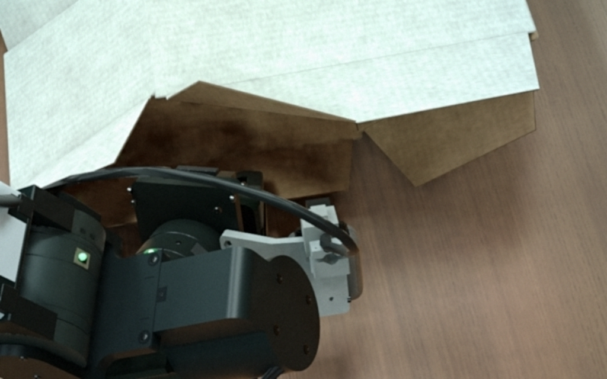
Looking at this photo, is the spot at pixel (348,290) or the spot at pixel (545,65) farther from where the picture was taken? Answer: The spot at pixel (545,65)
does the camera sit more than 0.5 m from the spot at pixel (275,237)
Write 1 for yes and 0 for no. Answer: 1
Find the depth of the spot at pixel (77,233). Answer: 0.495 m
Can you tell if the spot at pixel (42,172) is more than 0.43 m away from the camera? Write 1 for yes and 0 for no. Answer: 1
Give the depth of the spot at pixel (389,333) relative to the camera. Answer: 0.671 m
